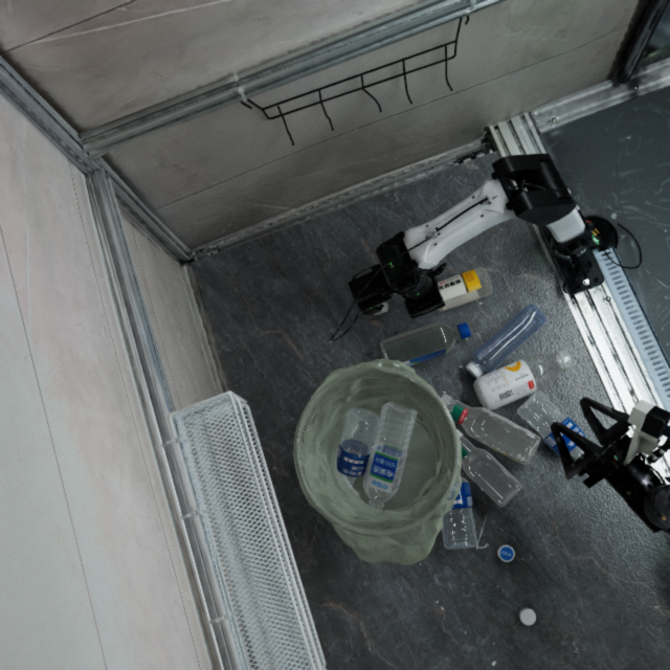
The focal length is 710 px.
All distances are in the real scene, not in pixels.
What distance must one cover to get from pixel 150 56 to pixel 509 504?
100.3 centimetres

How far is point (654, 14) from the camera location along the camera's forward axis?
4.220ft

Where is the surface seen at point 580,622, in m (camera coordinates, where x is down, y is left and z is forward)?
(0.528, -0.451, 1.301)

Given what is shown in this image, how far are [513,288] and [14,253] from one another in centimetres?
97.8

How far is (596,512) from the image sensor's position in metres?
1.339

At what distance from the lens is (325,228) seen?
154.0cm

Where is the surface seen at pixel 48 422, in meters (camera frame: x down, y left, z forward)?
(0.092, 0.302, 0.746)

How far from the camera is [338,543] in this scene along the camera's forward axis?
1.387m

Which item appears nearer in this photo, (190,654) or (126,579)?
(126,579)

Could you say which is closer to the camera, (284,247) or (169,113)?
(169,113)

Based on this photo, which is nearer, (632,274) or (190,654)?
(190,654)

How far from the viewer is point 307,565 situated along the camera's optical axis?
54.53 inches

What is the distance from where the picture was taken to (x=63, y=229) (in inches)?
38.83

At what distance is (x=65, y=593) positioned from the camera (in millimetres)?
659

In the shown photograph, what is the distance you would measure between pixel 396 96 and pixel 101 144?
0.549 meters

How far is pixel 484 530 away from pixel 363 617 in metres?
0.283

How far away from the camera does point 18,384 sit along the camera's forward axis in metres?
0.714
